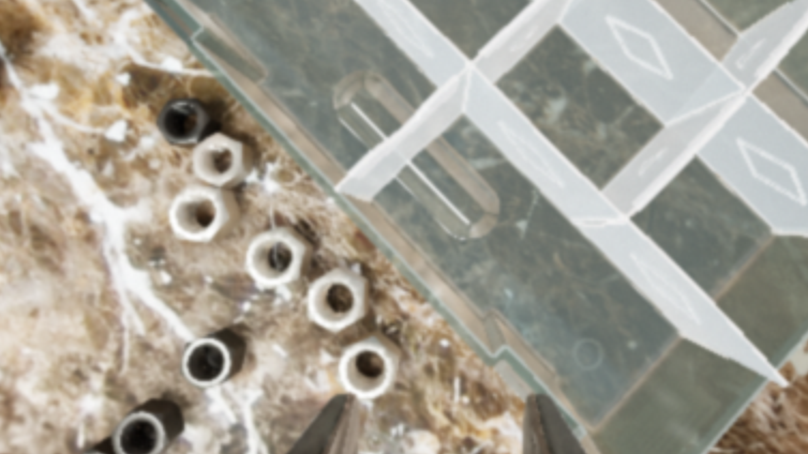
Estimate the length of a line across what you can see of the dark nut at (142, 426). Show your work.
Actual span ≈ 2.2 cm
Edges: (128, 412), (167, 450)
Apparent span = sqrt((167 - 128)^2 + (450 - 412)^2) = 54 px
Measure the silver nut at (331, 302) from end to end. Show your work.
Actual span ≈ 2.8 cm
Edges: (308, 316), (368, 281)
Apparent span = sqrt((368 - 308)^2 + (316 - 281)^2) = 69 px
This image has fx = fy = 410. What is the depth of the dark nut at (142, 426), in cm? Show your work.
Distance = focal length * actual span / apparent span = 410 * 2.2 / 54 = 16.7 cm
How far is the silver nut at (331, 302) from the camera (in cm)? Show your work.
Distance = focal length * actual span / apparent span = 410 * 2.8 / 69 = 16.6 cm
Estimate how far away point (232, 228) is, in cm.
18.5
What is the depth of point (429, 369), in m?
0.182
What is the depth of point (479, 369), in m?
0.183
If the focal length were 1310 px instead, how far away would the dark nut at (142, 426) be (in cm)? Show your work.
Distance = focal length * actual span / apparent span = 1310 * 2.2 / 54 = 53.4 cm
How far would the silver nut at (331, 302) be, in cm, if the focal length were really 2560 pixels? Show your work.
Distance = focal length * actual span / apparent span = 2560 * 2.8 / 69 = 103.9 cm
